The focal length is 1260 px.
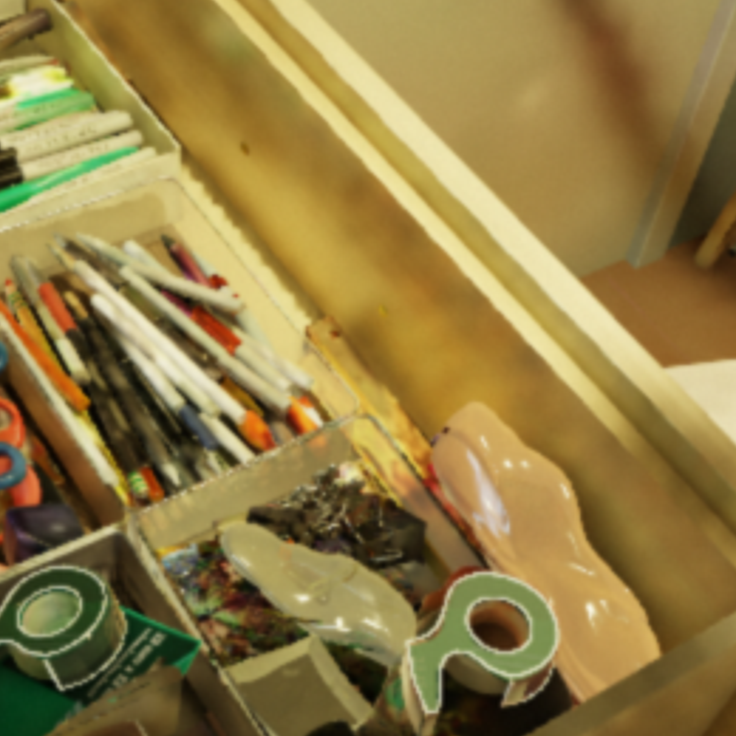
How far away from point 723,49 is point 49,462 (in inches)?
50.14

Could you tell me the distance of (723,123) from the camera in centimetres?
186.3

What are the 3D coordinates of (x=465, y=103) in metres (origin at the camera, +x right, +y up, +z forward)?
(0.114, 0.300, 1.534)

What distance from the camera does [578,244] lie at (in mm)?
1896

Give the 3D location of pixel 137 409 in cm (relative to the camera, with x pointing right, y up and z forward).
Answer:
(-12.8, -2.4, 70.0)

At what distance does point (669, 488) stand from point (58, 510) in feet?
1.03

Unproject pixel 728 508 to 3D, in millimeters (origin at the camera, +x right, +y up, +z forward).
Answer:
(164, -64, 569)

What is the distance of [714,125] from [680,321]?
0.28 m

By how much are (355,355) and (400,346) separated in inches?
1.43

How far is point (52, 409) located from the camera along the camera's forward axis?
2.285 feet

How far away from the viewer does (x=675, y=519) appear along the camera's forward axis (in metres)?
0.58

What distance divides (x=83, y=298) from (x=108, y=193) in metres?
0.07

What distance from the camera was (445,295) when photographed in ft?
2.27

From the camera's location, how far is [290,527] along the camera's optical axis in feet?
2.22

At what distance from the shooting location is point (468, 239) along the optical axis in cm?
67.7

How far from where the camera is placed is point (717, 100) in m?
1.79

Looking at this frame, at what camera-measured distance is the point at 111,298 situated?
75.1cm
